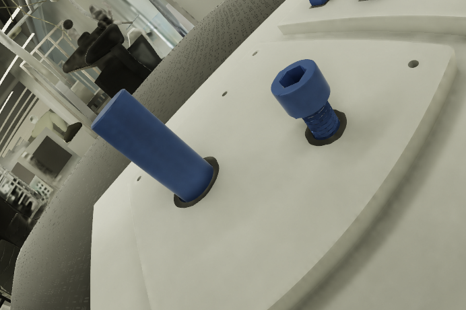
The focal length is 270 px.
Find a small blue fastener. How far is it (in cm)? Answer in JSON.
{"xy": [295, 94], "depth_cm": 5.4}
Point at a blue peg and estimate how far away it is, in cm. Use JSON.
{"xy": [165, 162], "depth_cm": 8.0}
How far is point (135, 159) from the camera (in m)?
0.079
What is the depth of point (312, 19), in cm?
11.3
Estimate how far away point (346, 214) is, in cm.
4.6
